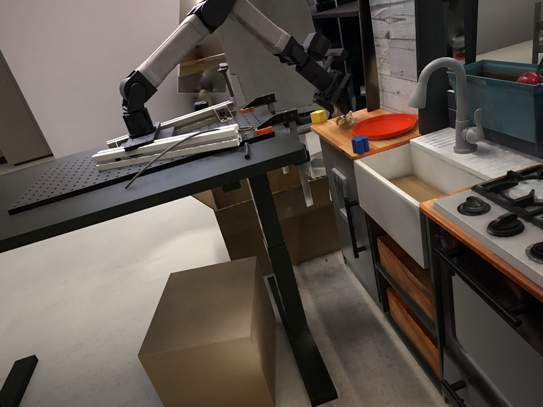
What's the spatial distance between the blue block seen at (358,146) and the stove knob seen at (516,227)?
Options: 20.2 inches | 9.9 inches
20.2 inches
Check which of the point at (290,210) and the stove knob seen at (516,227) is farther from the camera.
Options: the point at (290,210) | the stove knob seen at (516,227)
the point at (290,210)
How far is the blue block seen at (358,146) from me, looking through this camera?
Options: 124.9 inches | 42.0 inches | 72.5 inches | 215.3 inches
42.0 inches
